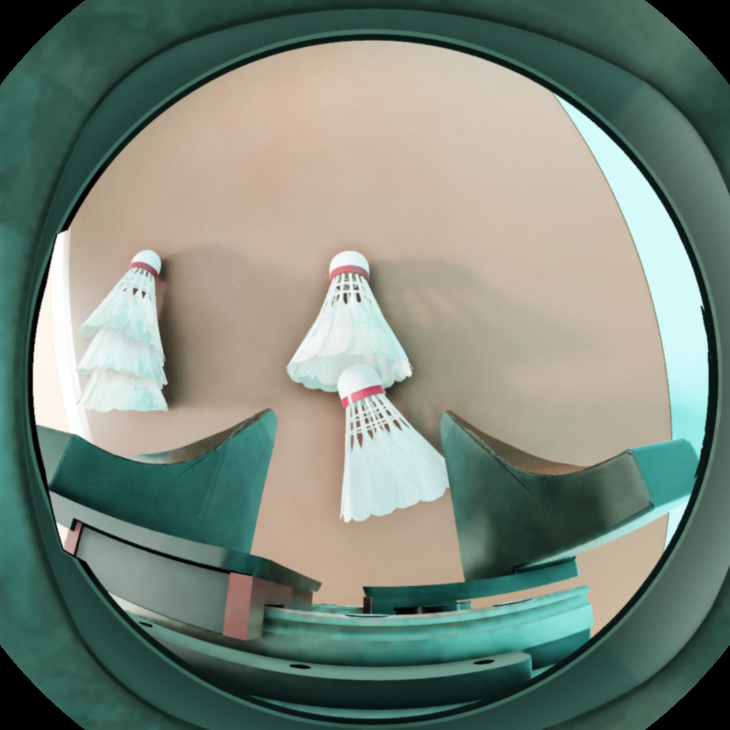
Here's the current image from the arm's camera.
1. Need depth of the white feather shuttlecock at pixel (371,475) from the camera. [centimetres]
13.7
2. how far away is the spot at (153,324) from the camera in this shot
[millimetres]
167
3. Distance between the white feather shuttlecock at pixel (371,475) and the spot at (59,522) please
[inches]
4.8
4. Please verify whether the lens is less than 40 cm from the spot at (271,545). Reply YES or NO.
YES
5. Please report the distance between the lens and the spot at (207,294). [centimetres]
19.0
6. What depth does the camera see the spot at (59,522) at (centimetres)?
2.6
